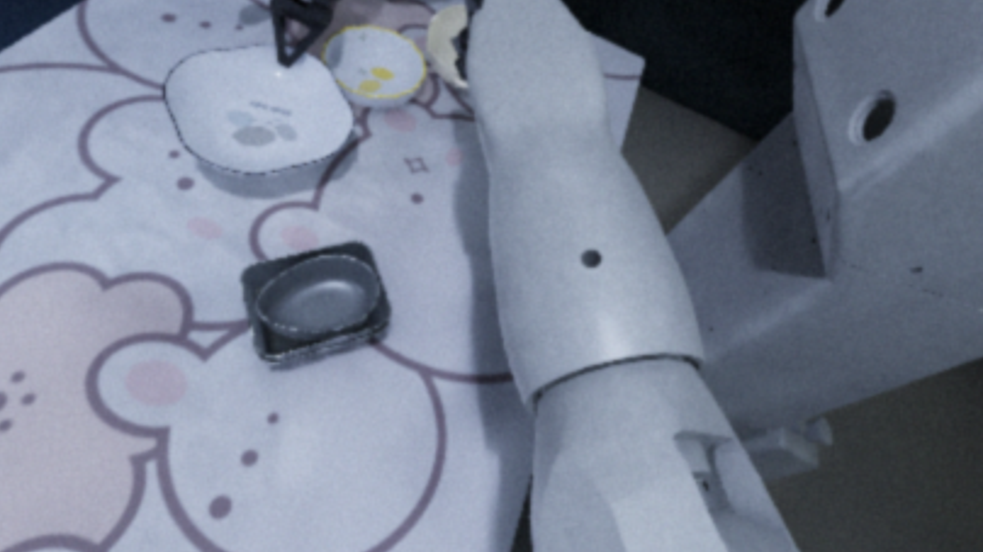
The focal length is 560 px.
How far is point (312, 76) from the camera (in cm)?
70.2
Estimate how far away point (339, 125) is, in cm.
67.6
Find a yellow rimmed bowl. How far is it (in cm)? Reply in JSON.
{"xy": [380, 64], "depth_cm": 84.6}
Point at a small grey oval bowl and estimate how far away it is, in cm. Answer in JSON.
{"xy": [315, 295], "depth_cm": 59.6}
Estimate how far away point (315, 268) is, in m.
0.588
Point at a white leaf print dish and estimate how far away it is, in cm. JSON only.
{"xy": [215, 96], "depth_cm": 65.5}
